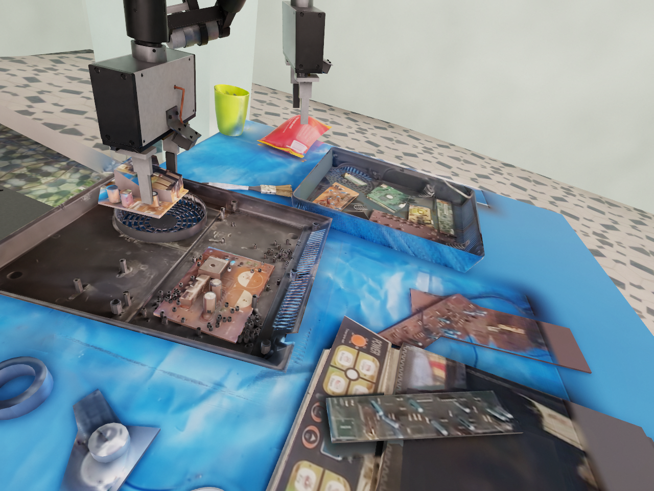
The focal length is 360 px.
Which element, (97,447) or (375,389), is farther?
(375,389)

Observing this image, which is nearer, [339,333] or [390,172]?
[339,333]

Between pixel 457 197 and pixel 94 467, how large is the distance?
2.546 ft

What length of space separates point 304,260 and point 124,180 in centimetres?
27.4

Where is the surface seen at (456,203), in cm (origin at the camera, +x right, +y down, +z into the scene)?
(29.9, -9.6, 82.1)

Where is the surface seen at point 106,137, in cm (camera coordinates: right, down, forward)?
(-24.3, -11.8, 39.1)

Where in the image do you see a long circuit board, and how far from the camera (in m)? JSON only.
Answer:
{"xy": [354, 415], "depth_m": 0.339}

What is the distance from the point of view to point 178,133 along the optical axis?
17.73 inches

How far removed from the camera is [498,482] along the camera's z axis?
318 millimetres

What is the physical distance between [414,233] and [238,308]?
37.6 cm

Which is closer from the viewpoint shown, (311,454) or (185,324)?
(311,454)

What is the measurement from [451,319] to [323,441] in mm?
267

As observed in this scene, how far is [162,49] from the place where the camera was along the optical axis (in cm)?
40.2

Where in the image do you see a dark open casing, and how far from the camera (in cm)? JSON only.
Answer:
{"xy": [359, 166], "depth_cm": 83.9}

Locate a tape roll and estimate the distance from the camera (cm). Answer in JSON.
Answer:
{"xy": [20, 363], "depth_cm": 32.0}

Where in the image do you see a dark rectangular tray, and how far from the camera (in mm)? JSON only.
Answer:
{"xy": [127, 274], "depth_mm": 436}

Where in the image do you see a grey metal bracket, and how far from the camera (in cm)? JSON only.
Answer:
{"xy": [107, 463], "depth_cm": 28.7}

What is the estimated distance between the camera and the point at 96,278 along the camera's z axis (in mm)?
421

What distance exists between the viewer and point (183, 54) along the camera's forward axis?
0.46 metres

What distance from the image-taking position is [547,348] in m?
0.50

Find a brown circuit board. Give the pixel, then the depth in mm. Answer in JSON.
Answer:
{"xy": [521, 333], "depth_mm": 515}

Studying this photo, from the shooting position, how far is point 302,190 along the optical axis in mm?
668

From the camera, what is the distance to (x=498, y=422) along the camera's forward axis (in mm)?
363
